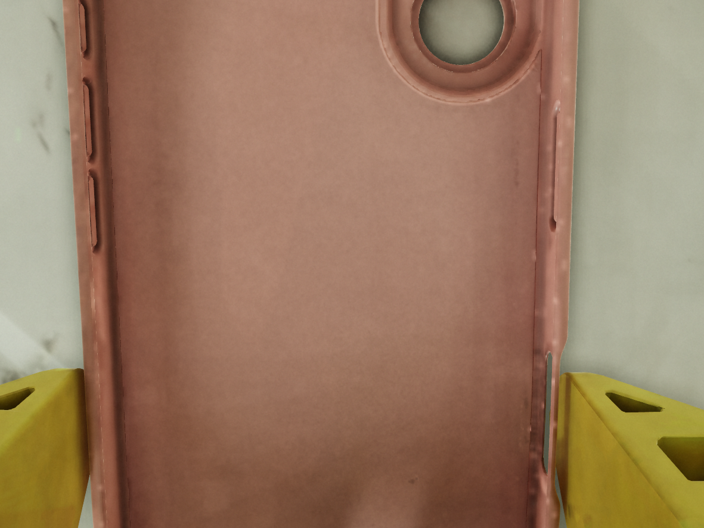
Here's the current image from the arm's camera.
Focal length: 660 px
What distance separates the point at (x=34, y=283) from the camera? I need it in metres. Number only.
0.126
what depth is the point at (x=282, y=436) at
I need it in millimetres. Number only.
112
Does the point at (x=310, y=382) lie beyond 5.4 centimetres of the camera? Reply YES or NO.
YES
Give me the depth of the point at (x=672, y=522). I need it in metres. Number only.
0.072
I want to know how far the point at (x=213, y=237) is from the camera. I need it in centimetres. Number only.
10.8
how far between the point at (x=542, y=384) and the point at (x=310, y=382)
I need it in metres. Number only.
0.039
